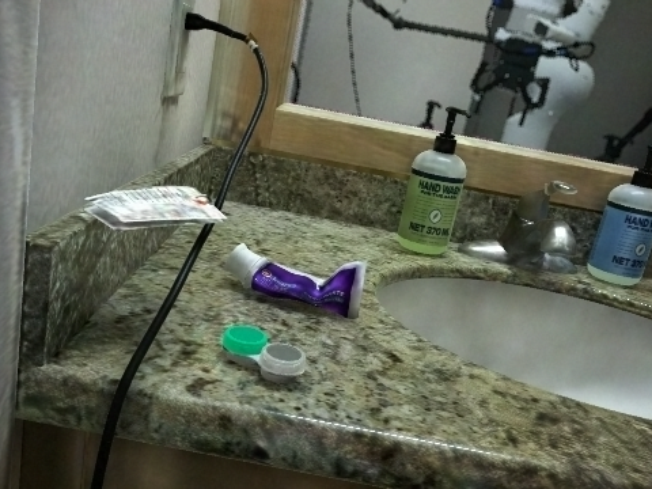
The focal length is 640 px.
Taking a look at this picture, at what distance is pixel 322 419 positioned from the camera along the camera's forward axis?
391 millimetres

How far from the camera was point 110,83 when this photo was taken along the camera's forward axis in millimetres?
478

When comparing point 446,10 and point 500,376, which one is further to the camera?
point 446,10

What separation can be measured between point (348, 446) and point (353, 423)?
0.048ft

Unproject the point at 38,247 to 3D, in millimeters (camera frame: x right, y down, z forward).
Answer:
(-168, 2, 364)

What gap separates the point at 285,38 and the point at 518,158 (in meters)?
0.355

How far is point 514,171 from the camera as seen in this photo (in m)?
0.890

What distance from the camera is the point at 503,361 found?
0.872 meters

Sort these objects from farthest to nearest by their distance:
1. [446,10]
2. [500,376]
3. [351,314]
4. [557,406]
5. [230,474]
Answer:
[446,10] → [351,314] → [500,376] → [557,406] → [230,474]

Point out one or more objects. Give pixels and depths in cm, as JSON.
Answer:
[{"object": "tap", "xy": [538, 242], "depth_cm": 81.3}, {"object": "blue soap pump bottle", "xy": [624, 224], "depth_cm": 83.3}, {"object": "faucet", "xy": [535, 212], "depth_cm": 83.6}, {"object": "power cord", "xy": [125, 385], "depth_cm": 37.1}, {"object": "purple toothpaste tube", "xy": [280, 277], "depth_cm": 57.5}]

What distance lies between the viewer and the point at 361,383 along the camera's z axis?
445 mm

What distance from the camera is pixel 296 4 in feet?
2.748

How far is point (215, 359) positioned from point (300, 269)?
0.241 metres

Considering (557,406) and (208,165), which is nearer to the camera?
(557,406)

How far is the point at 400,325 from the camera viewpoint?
56.7cm

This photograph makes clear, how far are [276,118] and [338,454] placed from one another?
1.883 feet

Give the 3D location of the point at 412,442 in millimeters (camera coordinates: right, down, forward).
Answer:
(52, 120, 389)

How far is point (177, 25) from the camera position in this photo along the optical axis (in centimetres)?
61.6
